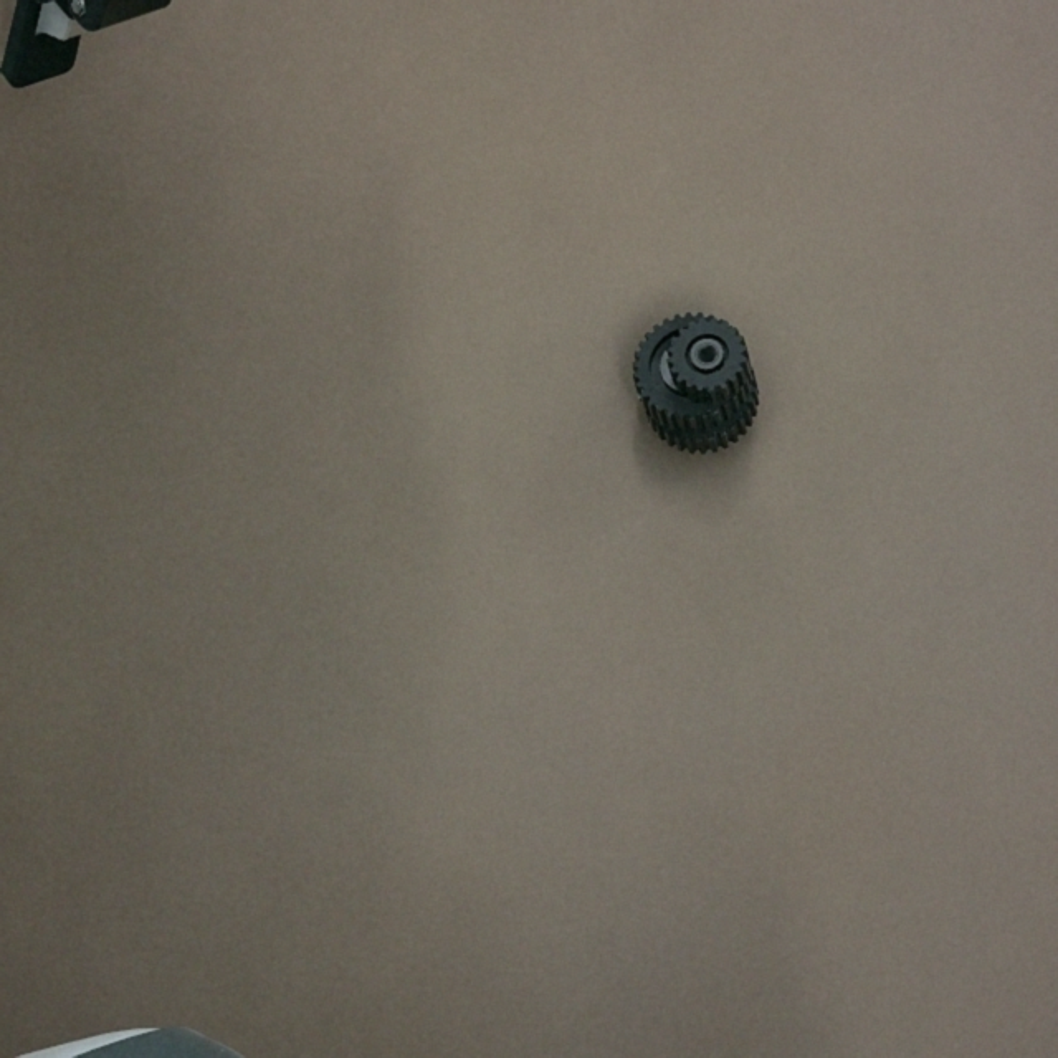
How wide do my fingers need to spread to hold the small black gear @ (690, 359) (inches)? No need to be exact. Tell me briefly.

I'd put it at 1 inch.

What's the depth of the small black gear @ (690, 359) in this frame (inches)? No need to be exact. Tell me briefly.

About 44 inches from the camera.

